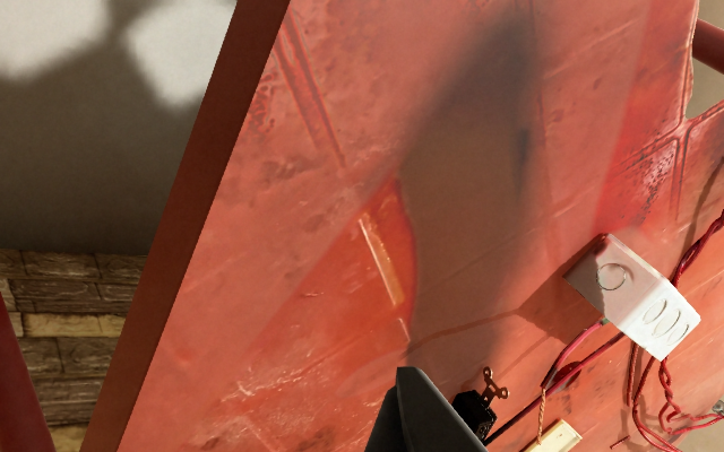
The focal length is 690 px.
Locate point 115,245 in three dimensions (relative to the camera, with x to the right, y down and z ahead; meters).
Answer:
(-0.431, 0.035, 1.204)

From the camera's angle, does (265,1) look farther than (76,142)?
No

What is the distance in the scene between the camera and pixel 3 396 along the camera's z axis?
703 millimetres

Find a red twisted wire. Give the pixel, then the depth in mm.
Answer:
(718, 409), 942 mm

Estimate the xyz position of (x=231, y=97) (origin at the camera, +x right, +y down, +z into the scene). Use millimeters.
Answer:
(-58, -57, 307)

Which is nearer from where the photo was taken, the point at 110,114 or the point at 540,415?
the point at 540,415

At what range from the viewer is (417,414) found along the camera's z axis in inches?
2.74

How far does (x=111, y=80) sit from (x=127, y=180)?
7.12 inches

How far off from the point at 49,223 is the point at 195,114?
0.966 feet

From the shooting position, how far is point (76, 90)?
3.315 ft

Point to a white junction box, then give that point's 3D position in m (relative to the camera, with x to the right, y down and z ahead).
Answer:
[637, 283], at (0.189, 0.039, 0.472)

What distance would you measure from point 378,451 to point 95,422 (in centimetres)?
39.4

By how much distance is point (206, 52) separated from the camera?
1074mm

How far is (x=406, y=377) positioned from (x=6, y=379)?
29.69 inches

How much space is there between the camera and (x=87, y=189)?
111.3 centimetres

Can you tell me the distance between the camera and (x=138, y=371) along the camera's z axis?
1.205 ft

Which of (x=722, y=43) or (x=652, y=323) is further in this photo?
(x=722, y=43)

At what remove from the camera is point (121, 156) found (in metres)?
1.11

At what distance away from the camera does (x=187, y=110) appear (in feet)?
3.66
